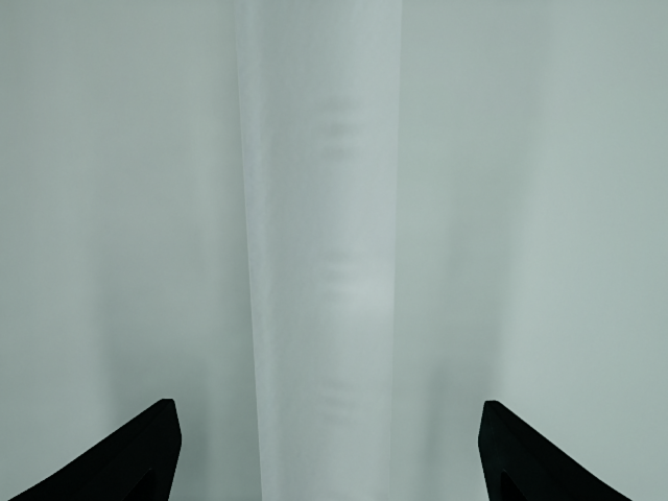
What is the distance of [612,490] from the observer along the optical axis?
0.07 m

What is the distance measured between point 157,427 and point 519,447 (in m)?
0.07

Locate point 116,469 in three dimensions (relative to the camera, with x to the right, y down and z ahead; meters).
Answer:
(-0.038, 0.038, 0.078)

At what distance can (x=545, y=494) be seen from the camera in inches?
2.90

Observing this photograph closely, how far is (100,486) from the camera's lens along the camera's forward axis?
0.242 ft

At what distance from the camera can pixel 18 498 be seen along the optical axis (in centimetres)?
6.6

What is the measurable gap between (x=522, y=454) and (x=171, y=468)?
0.08 m

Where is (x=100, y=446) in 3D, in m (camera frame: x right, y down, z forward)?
(-0.042, 0.035, 0.081)

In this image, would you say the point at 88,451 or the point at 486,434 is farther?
the point at 486,434

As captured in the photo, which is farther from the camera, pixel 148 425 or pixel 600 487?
pixel 148 425

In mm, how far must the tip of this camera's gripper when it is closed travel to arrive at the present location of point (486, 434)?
36

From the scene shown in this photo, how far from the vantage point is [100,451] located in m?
0.08

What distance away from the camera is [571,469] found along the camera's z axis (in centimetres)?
7.3

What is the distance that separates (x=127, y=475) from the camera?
0.08 metres

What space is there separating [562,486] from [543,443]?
0.044ft

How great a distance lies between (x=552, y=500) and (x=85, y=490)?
74 millimetres

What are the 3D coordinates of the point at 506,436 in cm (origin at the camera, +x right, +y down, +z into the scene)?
(3.4, 3.7, 8.9)

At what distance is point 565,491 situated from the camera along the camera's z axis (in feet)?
0.22

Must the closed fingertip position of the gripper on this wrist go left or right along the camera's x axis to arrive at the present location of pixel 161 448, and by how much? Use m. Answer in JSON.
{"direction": "left", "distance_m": 0.036}

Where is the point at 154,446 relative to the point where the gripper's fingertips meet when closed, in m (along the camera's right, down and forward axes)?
(-0.036, 0.001, -0.013)

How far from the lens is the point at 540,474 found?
75mm

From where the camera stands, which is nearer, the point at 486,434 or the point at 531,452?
the point at 531,452

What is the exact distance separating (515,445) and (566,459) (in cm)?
1.0
